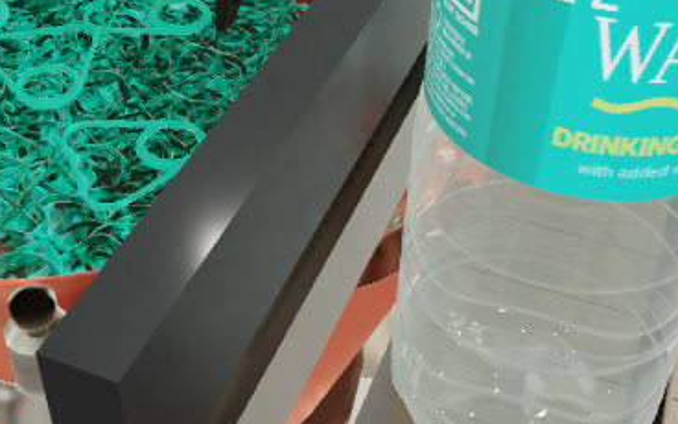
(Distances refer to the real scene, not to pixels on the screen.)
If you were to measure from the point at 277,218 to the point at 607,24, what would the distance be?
0.093 m

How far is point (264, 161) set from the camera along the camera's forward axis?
250mm

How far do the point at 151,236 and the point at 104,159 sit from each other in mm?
282

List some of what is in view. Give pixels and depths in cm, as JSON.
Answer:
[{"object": "green carry ring", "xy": [105, 207], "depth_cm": 43.2}]

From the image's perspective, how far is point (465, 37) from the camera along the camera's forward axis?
26.5 centimetres

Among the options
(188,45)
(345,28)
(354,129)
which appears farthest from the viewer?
(188,45)

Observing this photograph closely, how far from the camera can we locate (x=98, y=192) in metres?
0.472

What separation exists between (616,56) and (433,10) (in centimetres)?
5.9

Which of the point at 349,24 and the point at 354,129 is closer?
the point at 349,24

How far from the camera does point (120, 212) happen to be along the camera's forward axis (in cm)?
47.2

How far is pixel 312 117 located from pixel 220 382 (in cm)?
7.2

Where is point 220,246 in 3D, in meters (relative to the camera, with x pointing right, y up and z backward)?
(-0.027, -0.008, -0.233)

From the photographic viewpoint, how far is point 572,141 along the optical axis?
26.1 cm

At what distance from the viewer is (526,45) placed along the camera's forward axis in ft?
0.820

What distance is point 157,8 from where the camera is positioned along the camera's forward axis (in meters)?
0.531

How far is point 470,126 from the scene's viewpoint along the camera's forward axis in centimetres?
27.8

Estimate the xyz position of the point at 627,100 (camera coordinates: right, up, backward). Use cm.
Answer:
(6.8, 2.7, -25.0)

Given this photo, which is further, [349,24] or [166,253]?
[349,24]
